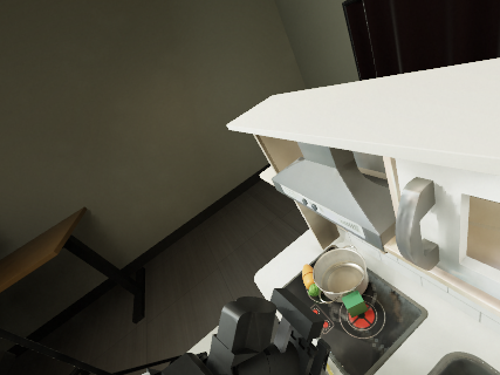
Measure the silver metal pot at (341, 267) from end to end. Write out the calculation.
Physical span ≈ 11.7 cm
Edges: (315, 282), (366, 266)
Span in pixels = √((366 - 315)² + (282 - 266)²) = 53 px
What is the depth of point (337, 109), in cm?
25.7
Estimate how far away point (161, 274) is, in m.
1.983
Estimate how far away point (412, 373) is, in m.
0.374
